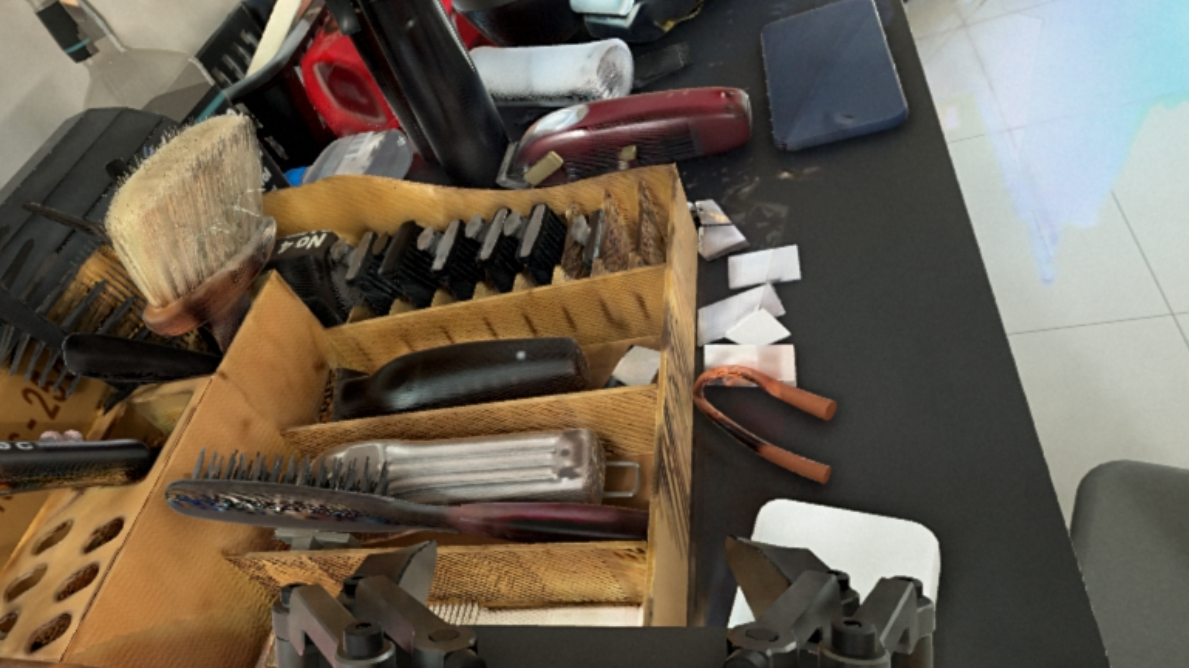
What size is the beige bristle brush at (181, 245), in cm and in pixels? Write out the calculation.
Physical size ~ 12.1 cm
Endpoints: (150, 328), (232, 114)
Size in the image = sqrt((232 - 150)**2 + (328 - 114)**2) = 229 px
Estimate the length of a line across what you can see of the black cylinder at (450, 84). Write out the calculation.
Physical size ~ 5.6 cm
Endpoints: (409, 105), (477, 71)
Size in the image = sqrt((477 - 409)**2 + (105 - 71)**2) = 76 px
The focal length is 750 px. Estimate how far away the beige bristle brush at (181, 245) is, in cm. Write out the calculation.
Depth = focal length * physical size / size in the image = 750 * 12.1 / 229 = 39.6 cm
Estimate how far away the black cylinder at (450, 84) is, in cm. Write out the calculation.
Depth = focal length * physical size / size in the image = 750 * 5.6 / 76 = 55.3 cm
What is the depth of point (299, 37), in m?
0.707
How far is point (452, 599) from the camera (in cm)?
37.1
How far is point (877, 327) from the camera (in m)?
0.374
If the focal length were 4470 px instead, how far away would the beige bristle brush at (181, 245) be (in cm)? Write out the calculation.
Depth = focal length * physical size / size in the image = 4470 * 12.1 / 229 = 236.2 cm
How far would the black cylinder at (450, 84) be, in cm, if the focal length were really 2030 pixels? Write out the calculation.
Depth = focal length * physical size / size in the image = 2030 * 5.6 / 76 = 149.6 cm
